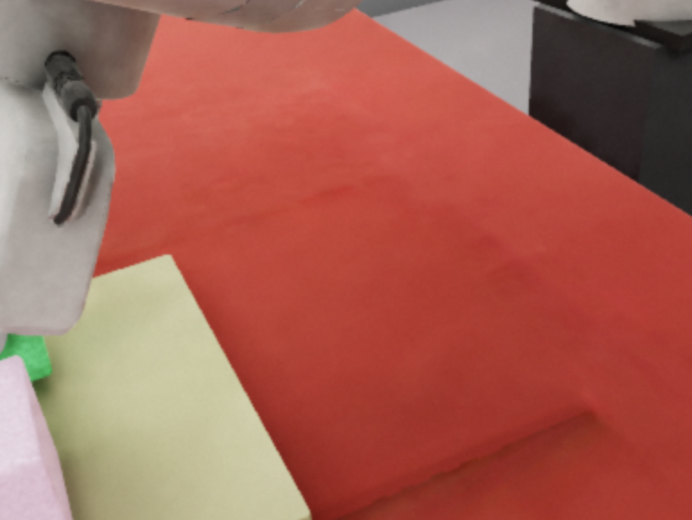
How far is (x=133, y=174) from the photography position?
0.595 metres

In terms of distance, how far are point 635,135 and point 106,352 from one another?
1.628ft

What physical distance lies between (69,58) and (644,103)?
52.7cm

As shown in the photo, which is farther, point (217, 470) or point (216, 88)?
point (216, 88)

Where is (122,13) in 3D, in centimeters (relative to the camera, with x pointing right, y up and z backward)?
(-8.5, 9.3, -30.4)

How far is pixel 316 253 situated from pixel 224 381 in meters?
0.133

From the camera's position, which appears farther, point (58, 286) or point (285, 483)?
point (285, 483)

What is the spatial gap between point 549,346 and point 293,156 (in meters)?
0.254

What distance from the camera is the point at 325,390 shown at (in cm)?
40.7

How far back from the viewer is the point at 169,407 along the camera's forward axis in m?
0.376

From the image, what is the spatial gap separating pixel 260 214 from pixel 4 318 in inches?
10.70

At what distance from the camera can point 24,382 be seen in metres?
0.310

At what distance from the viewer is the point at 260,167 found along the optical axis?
1.934 ft

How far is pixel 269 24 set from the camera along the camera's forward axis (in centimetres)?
26.3

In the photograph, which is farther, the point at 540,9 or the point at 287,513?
the point at 540,9

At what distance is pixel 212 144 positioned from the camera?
625 mm

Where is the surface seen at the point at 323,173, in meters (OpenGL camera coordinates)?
(-0.016, 0.061, -0.577)

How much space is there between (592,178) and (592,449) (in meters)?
0.228

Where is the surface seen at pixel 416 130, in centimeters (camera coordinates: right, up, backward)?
(5.3, 9.7, -61.9)

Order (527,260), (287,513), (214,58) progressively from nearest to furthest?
(287,513) < (527,260) < (214,58)

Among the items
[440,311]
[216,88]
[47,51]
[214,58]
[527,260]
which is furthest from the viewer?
[214,58]

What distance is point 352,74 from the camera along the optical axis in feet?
2.334

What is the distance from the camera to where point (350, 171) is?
57.6cm
